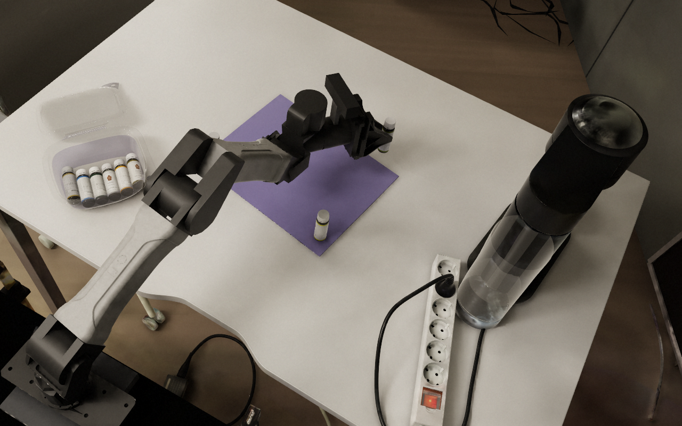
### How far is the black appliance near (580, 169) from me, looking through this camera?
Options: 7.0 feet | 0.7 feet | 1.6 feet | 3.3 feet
3.3 feet

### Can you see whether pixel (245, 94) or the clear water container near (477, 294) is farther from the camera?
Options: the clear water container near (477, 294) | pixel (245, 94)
pixel (245, 94)

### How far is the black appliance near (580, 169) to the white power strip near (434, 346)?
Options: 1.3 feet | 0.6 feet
1.3 feet

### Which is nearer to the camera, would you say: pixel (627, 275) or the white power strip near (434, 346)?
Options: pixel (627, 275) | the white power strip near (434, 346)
the white power strip near (434, 346)

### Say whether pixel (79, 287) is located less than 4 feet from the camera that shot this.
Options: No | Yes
No

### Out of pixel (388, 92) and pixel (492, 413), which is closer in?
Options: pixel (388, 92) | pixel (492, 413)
pixel (492, 413)

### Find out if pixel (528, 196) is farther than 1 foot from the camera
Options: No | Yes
Yes

